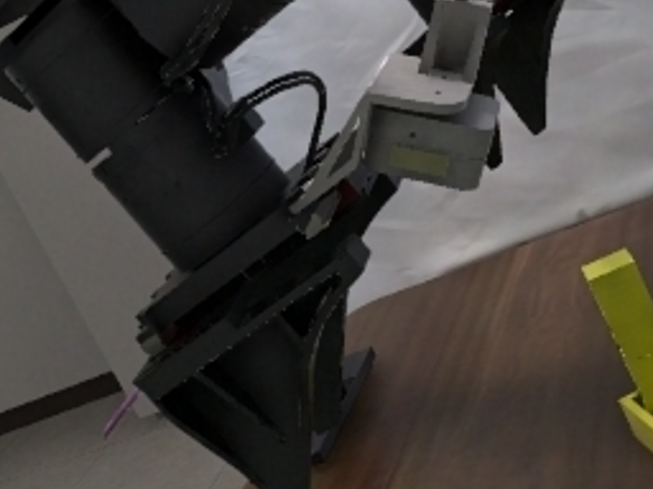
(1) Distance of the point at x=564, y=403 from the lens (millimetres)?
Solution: 1039 millimetres.
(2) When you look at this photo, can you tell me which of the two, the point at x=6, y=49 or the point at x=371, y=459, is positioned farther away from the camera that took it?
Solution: The point at x=371, y=459.
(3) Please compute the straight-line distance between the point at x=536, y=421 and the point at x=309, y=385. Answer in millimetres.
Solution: 564 millimetres.
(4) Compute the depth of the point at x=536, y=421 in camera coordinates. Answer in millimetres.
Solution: 1032 millimetres.
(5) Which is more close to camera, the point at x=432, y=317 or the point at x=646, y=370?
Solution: The point at x=646, y=370.
